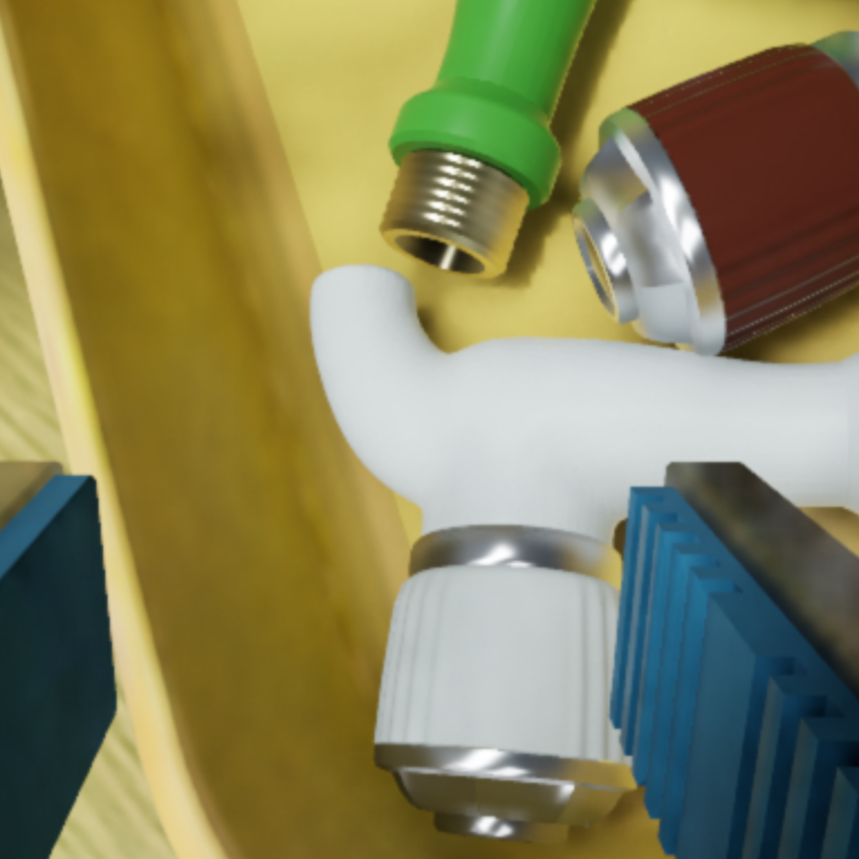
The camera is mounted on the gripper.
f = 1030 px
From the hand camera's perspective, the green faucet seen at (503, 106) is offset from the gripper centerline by 1.6 inches up.
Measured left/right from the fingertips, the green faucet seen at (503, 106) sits 0.7 inches right.
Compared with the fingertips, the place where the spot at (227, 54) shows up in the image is higher.
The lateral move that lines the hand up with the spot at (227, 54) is 1.1 inches left.
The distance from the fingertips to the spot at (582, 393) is 2.5 inches.
